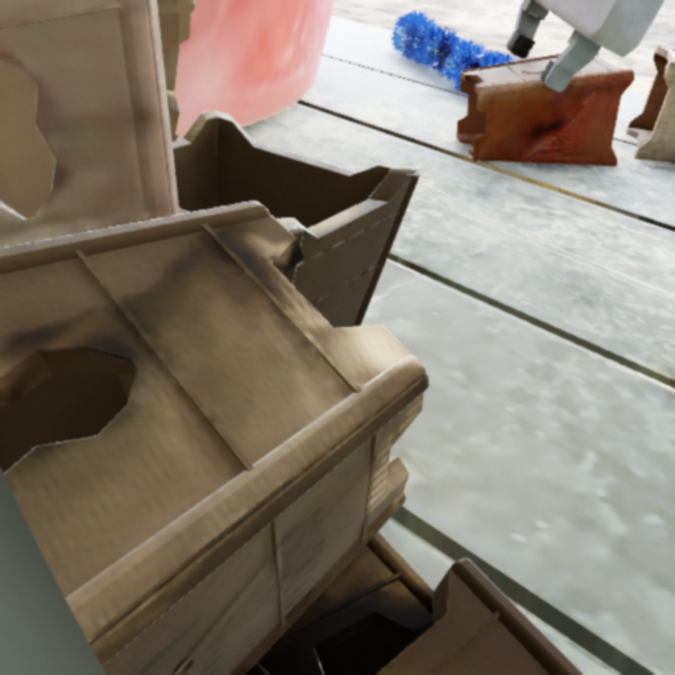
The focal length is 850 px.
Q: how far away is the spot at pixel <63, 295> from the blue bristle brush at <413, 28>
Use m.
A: 0.914 m
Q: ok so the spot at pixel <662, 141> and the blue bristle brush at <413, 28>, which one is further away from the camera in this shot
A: The blue bristle brush at <413, 28>
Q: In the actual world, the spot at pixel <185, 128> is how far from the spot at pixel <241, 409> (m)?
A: 0.565 m
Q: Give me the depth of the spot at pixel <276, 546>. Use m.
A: 0.162 m
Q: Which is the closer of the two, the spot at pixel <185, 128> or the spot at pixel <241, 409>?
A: The spot at pixel <241, 409>
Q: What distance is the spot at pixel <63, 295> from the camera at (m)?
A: 0.167 m
